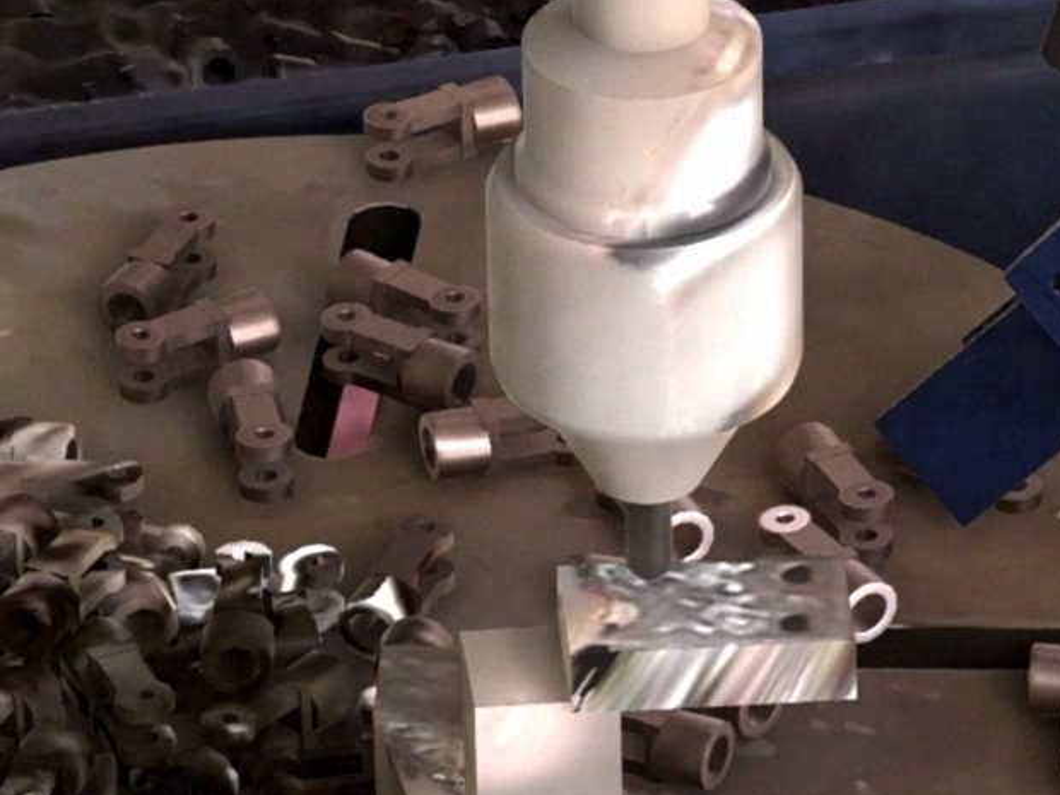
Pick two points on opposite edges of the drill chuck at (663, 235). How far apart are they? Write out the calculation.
Actual size ≈ 5.1 cm
Opposite edges: (487, 235), (801, 235)
Apparent size = 801 - 487 = 314 px
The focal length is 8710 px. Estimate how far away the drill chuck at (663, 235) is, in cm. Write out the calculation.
Depth = focal length × actual size / apparent size = 8710 × 5.1 / 314 = 141.5 cm
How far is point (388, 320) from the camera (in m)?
1.716
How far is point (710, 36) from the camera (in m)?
1.410
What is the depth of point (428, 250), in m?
1.763
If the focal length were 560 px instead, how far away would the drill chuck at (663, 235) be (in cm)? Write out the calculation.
Depth = focal length × actual size / apparent size = 560 × 5.1 / 314 = 9.1 cm
